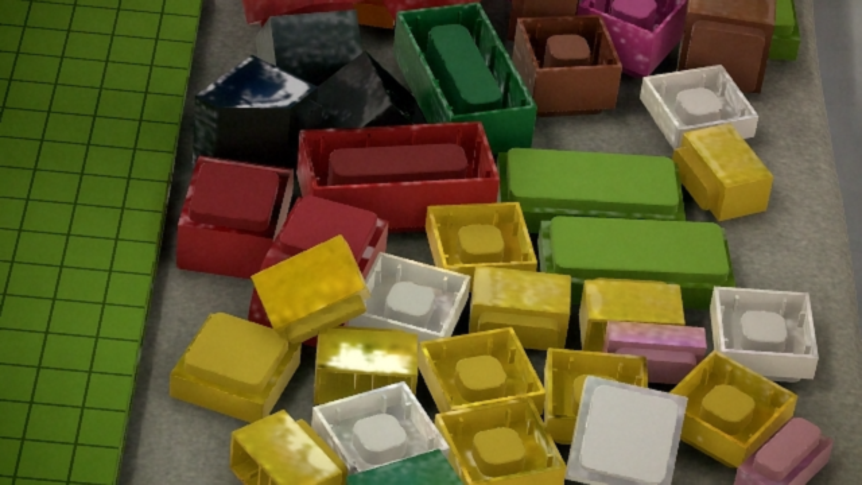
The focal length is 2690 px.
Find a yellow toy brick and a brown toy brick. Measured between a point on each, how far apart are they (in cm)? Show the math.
Yellow toy brick: at (717, 175), depth ≈ 93.6 cm
Brown toy brick: at (560, 80), depth ≈ 96.5 cm
Offset across the image ≈ 6.3 cm
Depth offset = 96.5 − 93.6 = 2.9 cm
Straight-line distance = √(offset across the image² + depth offset²) = √(6.3² + 2.9²) = 6.9 cm
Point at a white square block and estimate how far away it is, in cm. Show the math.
Location: (785, 352)
Opposite edges: (712, 331), (816, 338)
Size in pixels = √((816 − 712)² + (338 − 331)²) = 104 px
Actual size ≈ 3.4 cm
Distance = focal length × actual size ÷ size in pixels = 2690 × 3.4 ÷ 104 = 87.9 cm
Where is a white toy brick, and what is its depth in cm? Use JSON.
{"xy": [350, 426], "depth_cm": 84.0}
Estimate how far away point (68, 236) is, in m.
0.893
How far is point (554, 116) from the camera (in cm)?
97.9
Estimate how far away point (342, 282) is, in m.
0.854
